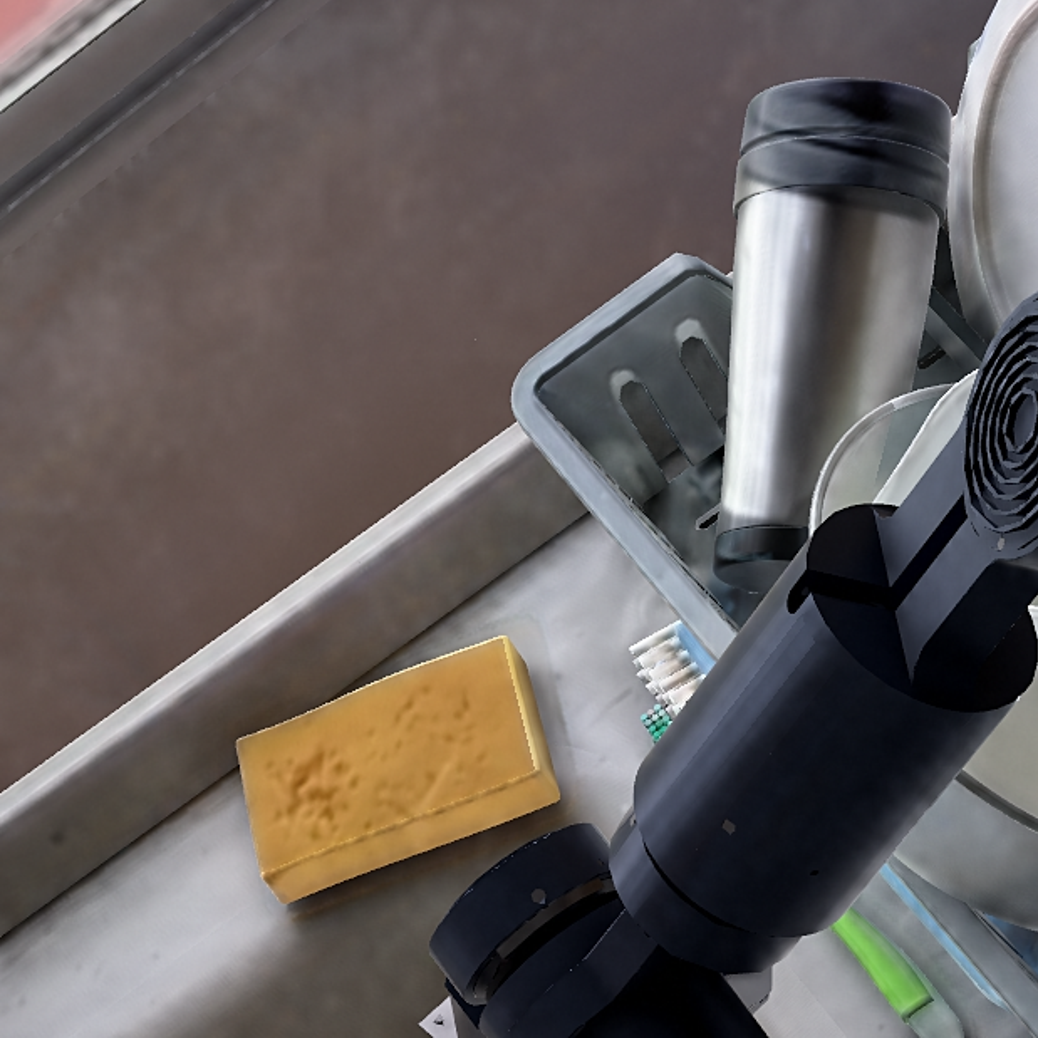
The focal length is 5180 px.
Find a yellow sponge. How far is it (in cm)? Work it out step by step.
Position in the image: (378, 795)
Endpoints: (250, 822), (539, 714)
Size in pixels = sqrt((539 - 250)^2 + (822 - 714)^2) = 309 px
Real size: about 11.5 cm
Depth = focal length * real size / size in pixels = 5180 * 11.5 / 309 = 192.8 cm
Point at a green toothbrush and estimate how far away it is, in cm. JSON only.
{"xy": [924, 1000], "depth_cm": 181.1}
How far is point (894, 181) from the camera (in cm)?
189.0
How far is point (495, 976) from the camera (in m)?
1.522
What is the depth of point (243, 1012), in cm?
192.0
